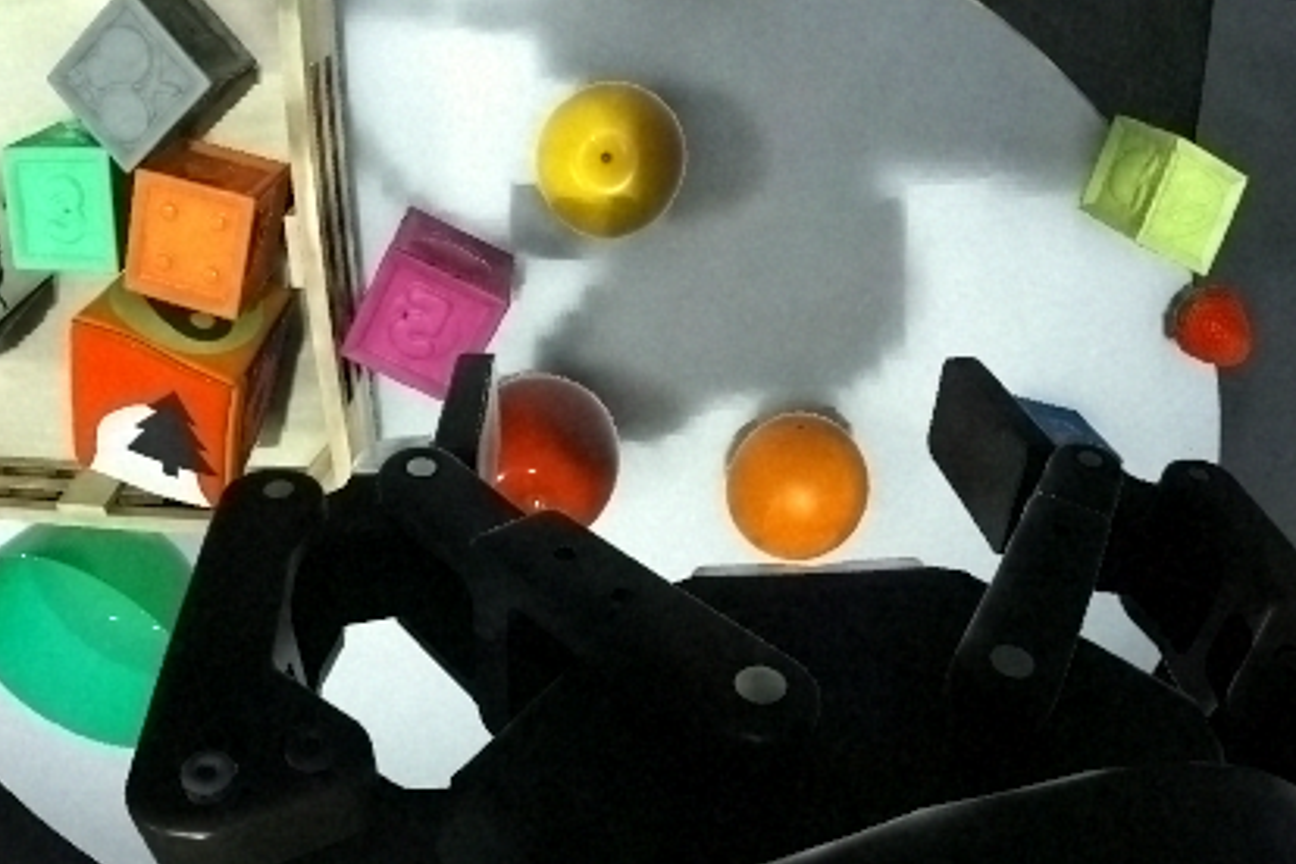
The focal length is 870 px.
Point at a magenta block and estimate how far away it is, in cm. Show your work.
Location: (421, 330)
Endpoints: (373, 279), (494, 337)
Span in the image = √((494 - 373)² + (337 - 279)²) = 134 px
Actual span ≈ 5.4 cm
Depth = focal length · actual span / span in the image = 870 · 5.4 / 134 = 35.1 cm
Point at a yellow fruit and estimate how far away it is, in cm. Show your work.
Location: (596, 161)
Endpoints: (610, 81), (610, 237)
Span in the image = 237 - 81 = 156 px
Actual span ≈ 6.0 cm
Depth = focal length · actual span / span in the image = 870 · 6.0 / 156 = 33.5 cm
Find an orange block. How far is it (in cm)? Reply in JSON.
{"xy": [223, 245], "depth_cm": 32.7}
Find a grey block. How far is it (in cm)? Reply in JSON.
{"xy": [129, 61], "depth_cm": 29.0}
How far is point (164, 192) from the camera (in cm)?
31.5
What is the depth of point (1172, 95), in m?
1.081
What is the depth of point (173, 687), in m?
0.074
